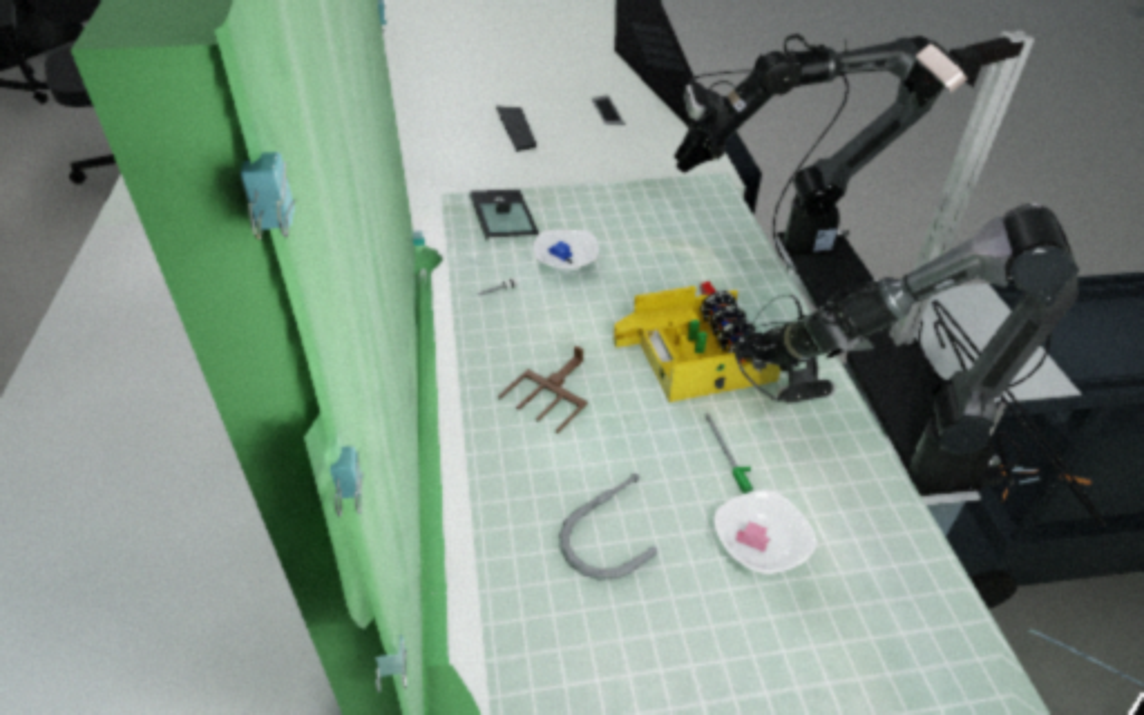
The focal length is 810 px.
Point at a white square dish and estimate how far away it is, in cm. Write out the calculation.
Position in the image: (586, 240)
Edges: (534, 250), (598, 250)
Size in the image = 598 - 534 = 64 px
Physical size ≈ 12.5 cm
Depth = focal length * physical size / size in the image = 810 * 12.5 / 64 = 158.2 cm
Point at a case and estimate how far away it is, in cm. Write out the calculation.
Position in the image: (651, 327)
Edges: (634, 295), (730, 390)
Size in the image = sqrt((730 - 634)^2 + (390 - 295)^2) = 135 px
Physical size ≈ 23.3 cm
Depth = focal length * physical size / size in the image = 810 * 23.3 / 135 = 139.8 cm
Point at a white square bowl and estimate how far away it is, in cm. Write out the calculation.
Position in the image: (785, 528)
Edges: (746, 493), (784, 569)
Size in the image = sqrt((784 - 746)^2 + (569 - 493)^2) = 85 px
Physical size ≈ 11.6 cm
Depth = focal length * physical size / size in the image = 810 * 11.6 / 85 = 110.5 cm
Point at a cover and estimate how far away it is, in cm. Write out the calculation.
Position in the image: (506, 211)
Edges: (476, 215), (529, 209)
Size in the image = sqrt((529 - 476)^2 + (215 - 209)^2) = 53 px
Physical size ≈ 11.6 cm
Depth = focal length * physical size / size in the image = 810 * 11.6 / 53 = 177.3 cm
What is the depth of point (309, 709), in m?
0.944
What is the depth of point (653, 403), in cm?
131.8
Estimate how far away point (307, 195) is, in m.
0.511
